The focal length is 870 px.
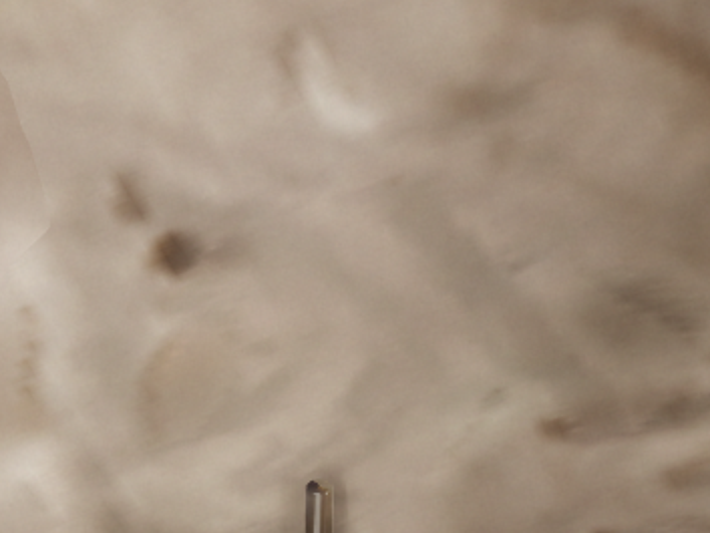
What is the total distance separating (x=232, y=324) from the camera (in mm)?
86

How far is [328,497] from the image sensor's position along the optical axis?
0.297 feet

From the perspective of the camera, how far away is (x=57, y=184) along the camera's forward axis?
0.260ft

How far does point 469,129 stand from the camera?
0.258 ft

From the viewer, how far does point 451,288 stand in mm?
86

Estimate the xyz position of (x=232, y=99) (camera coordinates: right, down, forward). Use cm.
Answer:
(-1.1, -1.5, 7.8)

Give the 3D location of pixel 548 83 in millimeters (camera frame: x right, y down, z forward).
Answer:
(17, -16, 76)

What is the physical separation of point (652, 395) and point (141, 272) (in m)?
0.052

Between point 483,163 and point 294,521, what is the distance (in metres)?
0.043

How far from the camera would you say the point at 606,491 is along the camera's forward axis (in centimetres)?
9.5

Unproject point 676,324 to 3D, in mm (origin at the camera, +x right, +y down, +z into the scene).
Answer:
(30, 5, 86)

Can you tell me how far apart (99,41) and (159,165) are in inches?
0.49

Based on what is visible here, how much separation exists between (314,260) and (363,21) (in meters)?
0.023

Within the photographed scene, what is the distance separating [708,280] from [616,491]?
0.084ft

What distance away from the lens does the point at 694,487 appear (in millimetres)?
94

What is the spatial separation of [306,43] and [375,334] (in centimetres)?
3.0

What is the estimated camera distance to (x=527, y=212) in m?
0.082

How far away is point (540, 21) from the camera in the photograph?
7.4cm
